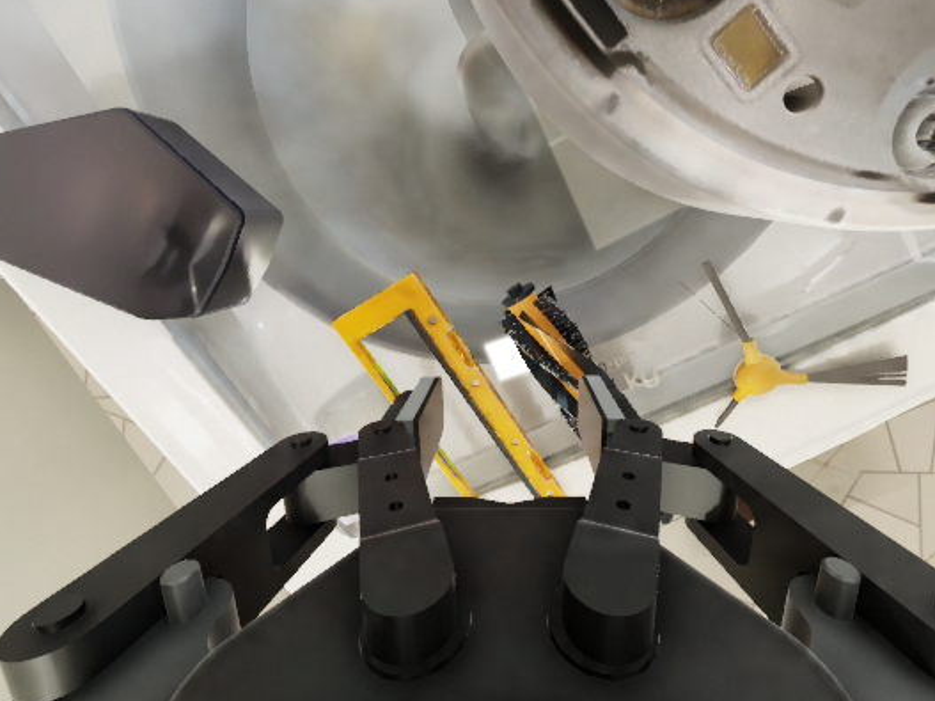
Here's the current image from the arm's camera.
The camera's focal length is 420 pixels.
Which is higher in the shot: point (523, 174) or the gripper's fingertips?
point (523, 174)

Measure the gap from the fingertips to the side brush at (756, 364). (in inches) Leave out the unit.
6.9

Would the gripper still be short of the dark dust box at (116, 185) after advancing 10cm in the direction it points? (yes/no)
no

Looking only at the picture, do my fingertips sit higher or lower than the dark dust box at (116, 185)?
lower

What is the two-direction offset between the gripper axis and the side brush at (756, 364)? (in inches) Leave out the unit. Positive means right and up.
[5.7, -0.7]

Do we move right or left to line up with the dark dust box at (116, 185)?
left

